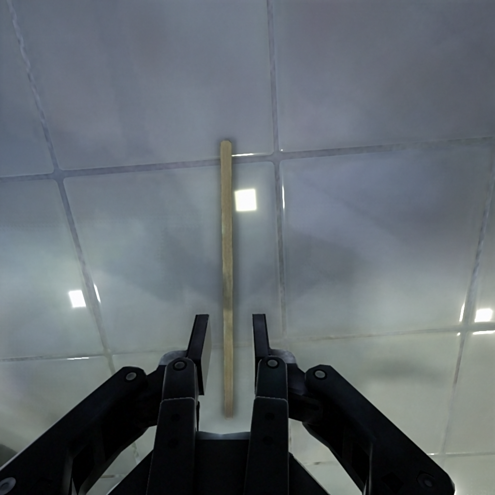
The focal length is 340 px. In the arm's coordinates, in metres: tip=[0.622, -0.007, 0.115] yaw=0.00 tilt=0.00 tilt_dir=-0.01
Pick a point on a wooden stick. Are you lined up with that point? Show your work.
Wooden stick: at (225, 182)
Going straight down, the gripper lands at: (233, 309)
Error right in the picture ≈ -0.003 m
Error up in the picture ≈ 0.076 m
Picture right, in the arm's axes = (cos(yaw), sin(yaw)) = (cos(0.00), sin(0.00)) = (1.000, 0.000)
Picture up, in the arm's axes = (-sin(yaw), cos(yaw)) = (0.000, 1.000)
Move = error right × picture right + error up × picture up = -0.003 × (1.000, 0.000) + 0.076 × (0.000, 1.000) = (-0.003, 0.076) m
Target = tip + move = (0.622, -0.007) + (-0.003, 0.076) = (0.619, 0.069) m
Distance to move = √((-0.003)² + 0.076²) = 0.076 m
Lined up (within 0.02 m)? 0.076 ≥ 0.02, so no
